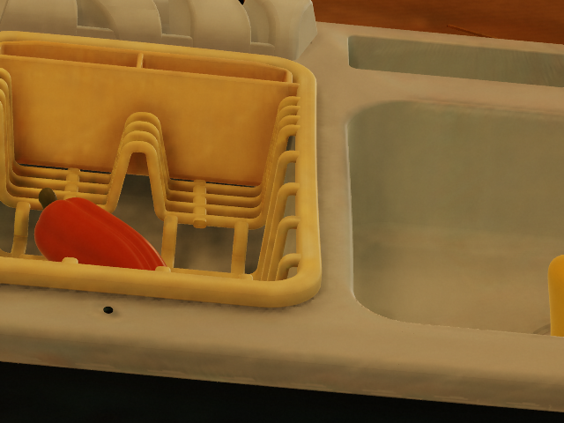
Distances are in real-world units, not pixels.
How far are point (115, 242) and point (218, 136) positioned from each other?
0.09 meters

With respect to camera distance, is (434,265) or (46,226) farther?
(434,265)

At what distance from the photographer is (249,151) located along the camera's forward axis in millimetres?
808

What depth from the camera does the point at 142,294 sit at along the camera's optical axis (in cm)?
66.1

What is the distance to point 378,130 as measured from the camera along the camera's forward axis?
0.81 m

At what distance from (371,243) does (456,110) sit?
0.06 m

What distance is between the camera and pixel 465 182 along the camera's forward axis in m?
0.83

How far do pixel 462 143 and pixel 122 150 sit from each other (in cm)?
13.6

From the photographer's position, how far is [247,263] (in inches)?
31.38

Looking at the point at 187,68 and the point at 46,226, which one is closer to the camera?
the point at 46,226

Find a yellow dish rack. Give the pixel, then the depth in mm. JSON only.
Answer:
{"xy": [236, 122], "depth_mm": 805}

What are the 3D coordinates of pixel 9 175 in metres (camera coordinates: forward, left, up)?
(0.795, 0.101, 0.013)

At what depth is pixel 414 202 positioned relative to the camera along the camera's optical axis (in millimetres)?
831

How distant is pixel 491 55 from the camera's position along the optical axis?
2.848 ft

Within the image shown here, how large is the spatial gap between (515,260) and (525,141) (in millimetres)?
47

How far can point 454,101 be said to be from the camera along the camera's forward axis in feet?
2.67

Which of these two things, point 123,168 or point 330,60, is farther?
point 330,60

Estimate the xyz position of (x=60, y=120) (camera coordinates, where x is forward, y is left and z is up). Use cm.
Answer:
(80.5, 8.3, 3.4)
